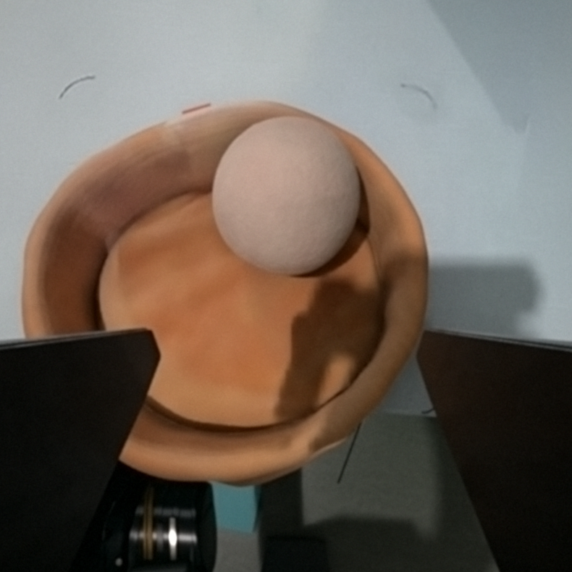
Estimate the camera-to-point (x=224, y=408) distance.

Point (x=224, y=408) sits about 21.9 cm away.

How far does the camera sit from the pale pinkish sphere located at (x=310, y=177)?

The depth is 17.1 cm.

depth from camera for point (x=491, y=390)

Maybe 6.5 cm.

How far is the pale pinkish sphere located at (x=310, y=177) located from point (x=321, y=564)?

It's about 86.2 cm.

